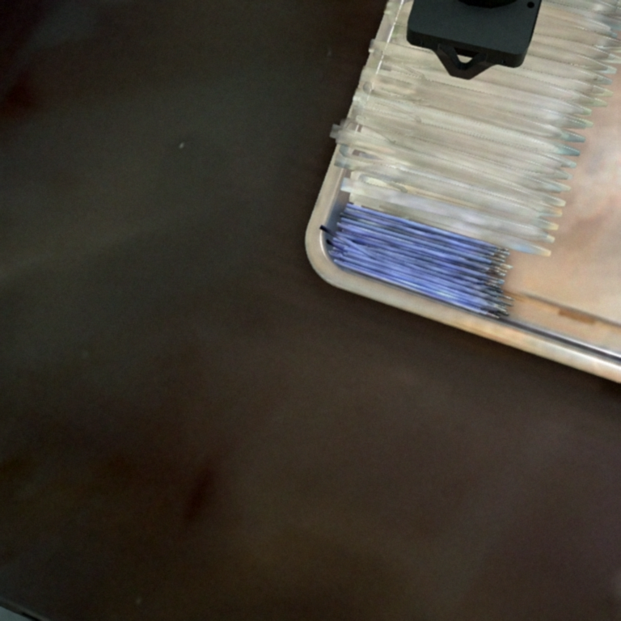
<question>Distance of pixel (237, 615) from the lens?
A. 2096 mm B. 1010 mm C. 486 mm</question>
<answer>C.</answer>
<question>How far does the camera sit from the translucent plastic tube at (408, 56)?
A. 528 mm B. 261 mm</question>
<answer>A.</answer>
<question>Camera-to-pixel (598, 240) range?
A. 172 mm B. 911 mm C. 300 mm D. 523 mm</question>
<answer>D.</answer>
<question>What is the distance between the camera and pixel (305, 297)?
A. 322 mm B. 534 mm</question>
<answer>B.</answer>
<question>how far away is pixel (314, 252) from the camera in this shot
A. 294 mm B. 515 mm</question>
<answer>B.</answer>
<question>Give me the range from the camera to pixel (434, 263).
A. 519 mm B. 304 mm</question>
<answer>A.</answer>
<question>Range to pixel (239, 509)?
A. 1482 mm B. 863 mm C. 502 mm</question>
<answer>C.</answer>
